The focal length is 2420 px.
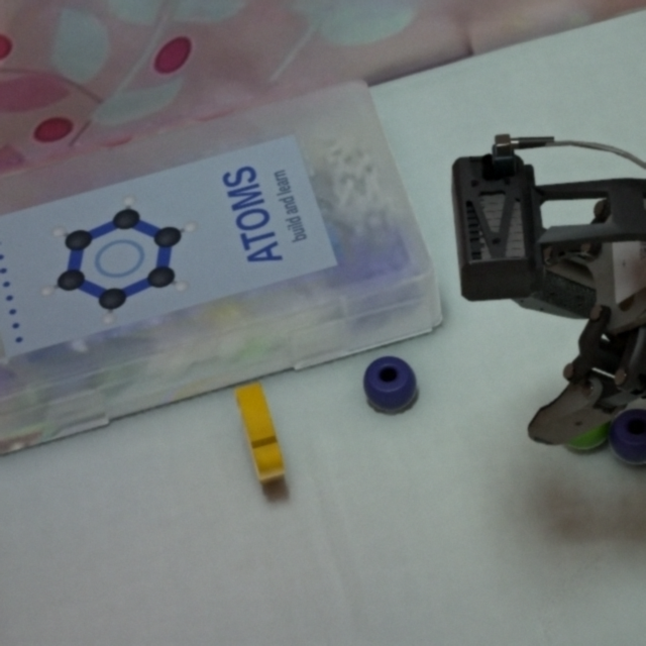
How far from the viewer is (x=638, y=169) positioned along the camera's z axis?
4.674 feet

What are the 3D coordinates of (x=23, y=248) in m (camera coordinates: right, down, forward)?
(-0.171, -0.042, 1.378)

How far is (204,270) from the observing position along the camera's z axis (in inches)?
53.27

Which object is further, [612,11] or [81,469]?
[612,11]

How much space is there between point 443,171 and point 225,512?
26.1cm

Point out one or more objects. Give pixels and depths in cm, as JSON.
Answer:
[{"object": "clear plastic case", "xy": [264, 195], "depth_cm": 138.0}, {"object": "purple bead", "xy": [397, 391], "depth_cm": 133.0}]

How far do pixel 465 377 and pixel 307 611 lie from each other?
168 millimetres

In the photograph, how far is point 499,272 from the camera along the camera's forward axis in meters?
1.07

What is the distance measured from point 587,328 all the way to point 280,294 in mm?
242

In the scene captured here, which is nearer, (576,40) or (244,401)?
(244,401)

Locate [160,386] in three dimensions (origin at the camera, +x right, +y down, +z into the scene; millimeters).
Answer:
(-90, 35, 1350)

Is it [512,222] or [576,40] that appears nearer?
[512,222]

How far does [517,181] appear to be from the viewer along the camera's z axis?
1.10 m

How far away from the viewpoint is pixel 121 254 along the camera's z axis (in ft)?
4.48

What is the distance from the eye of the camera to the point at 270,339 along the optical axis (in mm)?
1343

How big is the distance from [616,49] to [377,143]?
18.5cm

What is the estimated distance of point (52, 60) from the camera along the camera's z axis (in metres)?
1.39

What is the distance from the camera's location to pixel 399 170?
1.45 m
